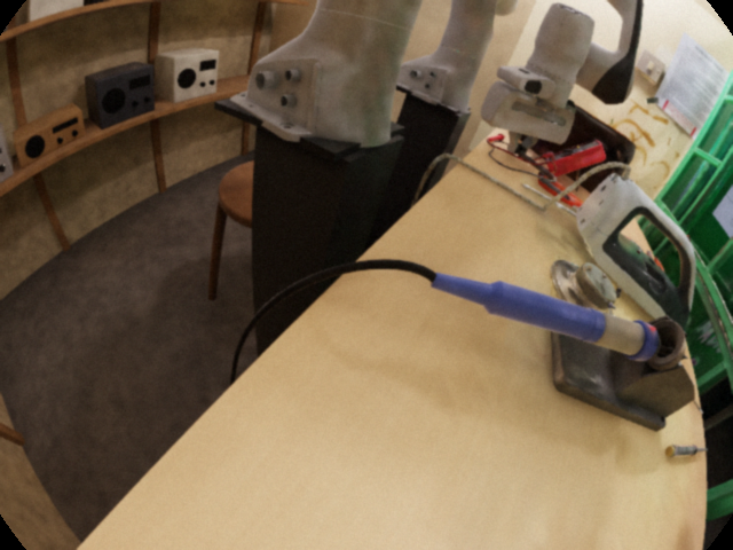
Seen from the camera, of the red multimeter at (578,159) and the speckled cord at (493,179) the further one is the red multimeter.
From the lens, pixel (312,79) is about 25.6 centimetres away.
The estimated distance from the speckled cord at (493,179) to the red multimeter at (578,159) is 28.2 centimetres.
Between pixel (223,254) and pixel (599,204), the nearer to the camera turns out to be pixel (599,204).
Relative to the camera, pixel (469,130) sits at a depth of 100.7 centimetres.
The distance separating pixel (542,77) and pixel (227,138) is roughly 167.7 centimetres.
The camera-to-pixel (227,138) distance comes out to 151.3 centimetres.
